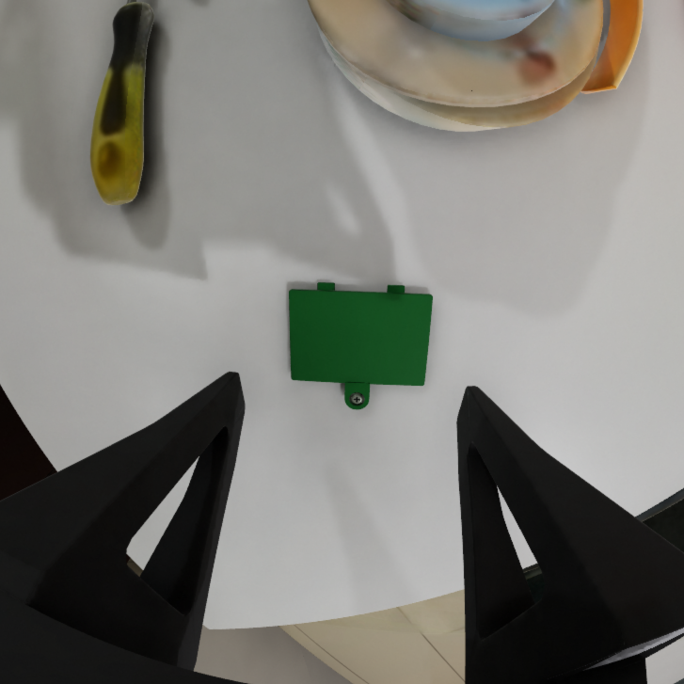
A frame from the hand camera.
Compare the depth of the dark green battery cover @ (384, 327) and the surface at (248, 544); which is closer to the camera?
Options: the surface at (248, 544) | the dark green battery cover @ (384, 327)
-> the dark green battery cover @ (384, 327)
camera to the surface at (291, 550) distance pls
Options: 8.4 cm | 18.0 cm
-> 18.0 cm
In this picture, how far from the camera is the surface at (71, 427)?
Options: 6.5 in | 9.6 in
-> 6.5 in
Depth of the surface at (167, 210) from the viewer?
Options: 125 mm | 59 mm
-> 125 mm
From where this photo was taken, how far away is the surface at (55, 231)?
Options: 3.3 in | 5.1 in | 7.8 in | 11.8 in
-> 5.1 in
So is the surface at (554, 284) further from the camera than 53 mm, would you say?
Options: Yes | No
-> Yes
